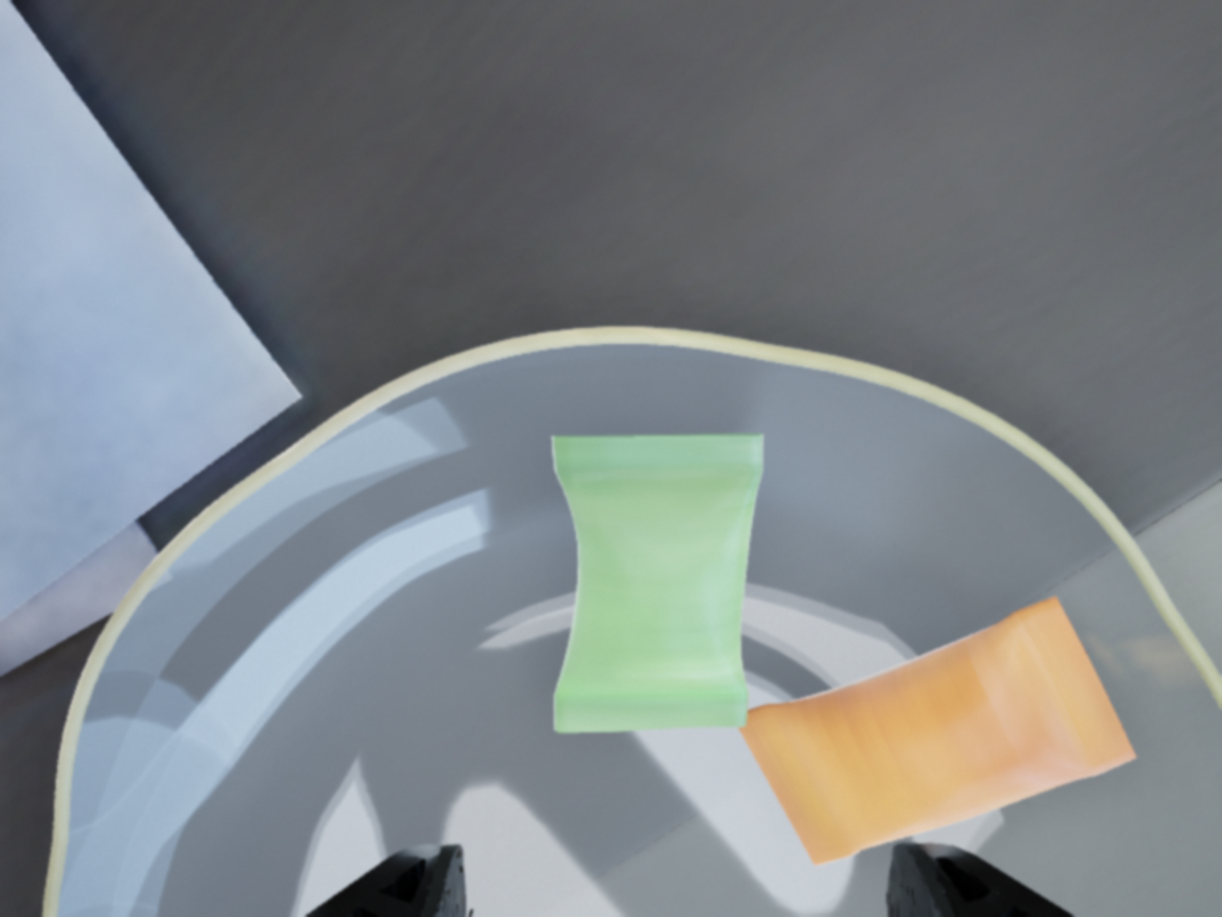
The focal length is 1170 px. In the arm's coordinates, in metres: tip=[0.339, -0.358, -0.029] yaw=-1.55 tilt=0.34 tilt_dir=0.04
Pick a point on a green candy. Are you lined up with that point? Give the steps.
Green candy: pixel (678, 634)
Where the gripper would land: (657, 659)
Offset right in the image ≈ 0.002 m
Offset up in the image ≈ 0.004 m
Image right, in the arm's axes = (cos(yaw), sin(yaw)) = (cos(-1.55), sin(-1.55)) = (0.021, -1.000)
Image up, in the arm's axes = (-sin(yaw), cos(yaw)) = (1.000, 0.021)
Move = offset right × image right + offset up × image up = 0.002 × (0.021, -1.000) + 0.004 × (1.000, 0.021) = (0.004, -0.002) m
Target = tip + move = (0.339, -0.358) + (0.004, -0.002) = (0.343, -0.360) m
Distance to move = √(0.004² + (-0.002)²) = 0.004 m
Lined up (within 0.02 m)? 0.004 < 0.02, so yes
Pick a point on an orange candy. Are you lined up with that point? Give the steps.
Orange candy: pixel (904, 721)
Where the gripper would land: (657, 659)
Offset right in the image ≈ 0.032 m
Offset up in the image ≈ -0.008 m
Image right, in the arm's axes = (cos(yaw), sin(yaw)) = (cos(-1.55), sin(-1.55)) = (0.021, -1.000)
Image up, in the arm's axes = (-sin(yaw), cos(yaw)) = (1.000, 0.021)
Move = offset right × image right + offset up × image up = 0.032 × (0.021, -1.000) + (-0.008) × (1.000, 0.021) = (-0.007, -0.032) m
Target = tip + move = (0.339, -0.358) + (-0.007, -0.032) = (0.332, -0.390) m
Distance to move = √((-0.007)² + (-0.032)²) = 0.033 m
Lined up (within 0.02 m)? 0.033 ≥ 0.02, so no
